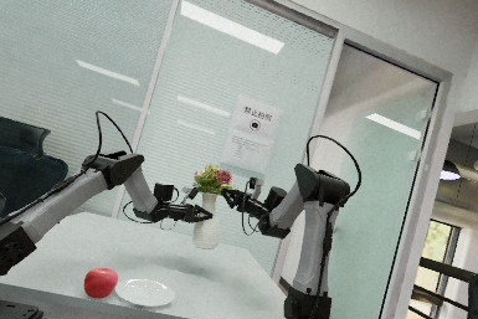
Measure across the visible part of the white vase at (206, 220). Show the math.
Actual size ≈ 20.2 cm
Opposite edges: (206, 193), (206, 249)
Size in the image = 249 − 193 = 56 px
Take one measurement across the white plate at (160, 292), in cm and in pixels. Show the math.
Actual size ≈ 15.0 cm
Opposite edges: (116, 292), (173, 292)
Size in the image = 173 − 116 = 57 px
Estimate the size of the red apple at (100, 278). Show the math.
Actual size ≈ 7.3 cm
Opposite edges: (97, 297), (103, 266)
Size in the image = √((103 − 97)² + (297 − 266)²) = 32 px
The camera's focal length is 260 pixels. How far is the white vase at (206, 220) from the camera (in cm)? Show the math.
Distance from the camera = focal length × actual size / size in the image = 260 × 20.2 / 56 = 93.8 cm
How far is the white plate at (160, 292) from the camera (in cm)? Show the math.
Distance from the camera = focal length × actual size / size in the image = 260 × 15.0 / 57 = 68.4 cm
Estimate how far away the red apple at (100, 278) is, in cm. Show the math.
Distance from the camera = focal length × actual size / size in the image = 260 × 7.3 / 32 = 59.3 cm
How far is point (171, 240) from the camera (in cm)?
140.2
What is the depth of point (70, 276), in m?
0.70
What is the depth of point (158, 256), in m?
1.06
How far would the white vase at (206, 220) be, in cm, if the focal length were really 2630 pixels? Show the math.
Distance from the camera = focal length × actual size / size in the image = 2630 × 20.2 / 56 = 948.7 cm
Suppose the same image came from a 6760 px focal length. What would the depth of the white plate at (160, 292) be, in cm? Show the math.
Distance from the camera = focal length × actual size / size in the image = 6760 × 15.0 / 57 = 1778.9 cm
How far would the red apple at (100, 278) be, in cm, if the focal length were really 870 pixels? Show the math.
Distance from the camera = focal length × actual size / size in the image = 870 × 7.3 / 32 = 198.5 cm
